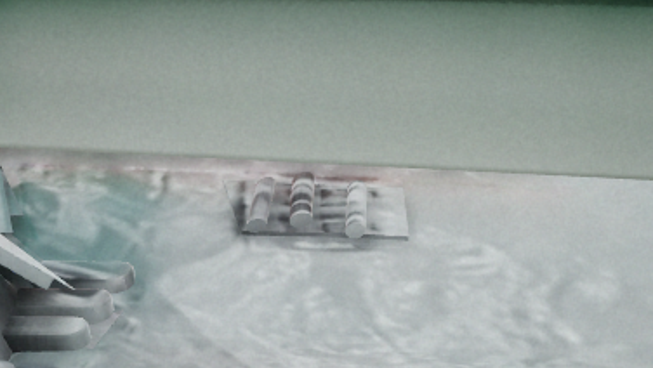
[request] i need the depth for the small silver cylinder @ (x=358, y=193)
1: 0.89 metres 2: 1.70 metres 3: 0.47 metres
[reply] 2: 1.70 metres
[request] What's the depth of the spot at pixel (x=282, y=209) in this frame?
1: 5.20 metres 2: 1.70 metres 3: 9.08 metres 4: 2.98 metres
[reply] 2: 1.70 metres
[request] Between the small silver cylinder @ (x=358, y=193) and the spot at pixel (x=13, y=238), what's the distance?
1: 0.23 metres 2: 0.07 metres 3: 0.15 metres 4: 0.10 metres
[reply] 3: 0.15 metres
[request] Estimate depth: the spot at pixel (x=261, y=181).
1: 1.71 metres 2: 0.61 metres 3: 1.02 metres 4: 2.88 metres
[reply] 1: 1.71 metres
